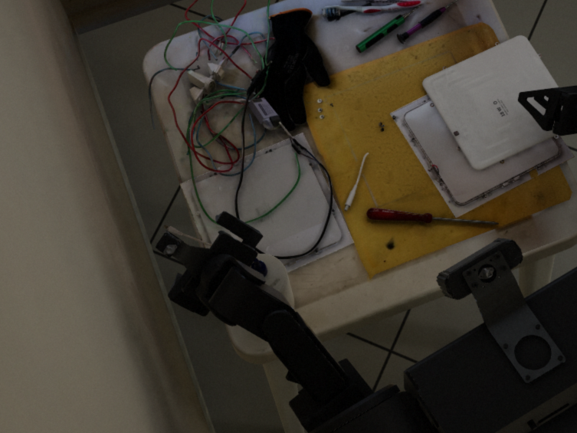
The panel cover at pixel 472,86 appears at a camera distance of 2.09 metres.
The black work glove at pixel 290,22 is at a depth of 2.16 metres.
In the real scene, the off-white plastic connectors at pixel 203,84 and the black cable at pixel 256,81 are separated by 0.09 metres, point to point.
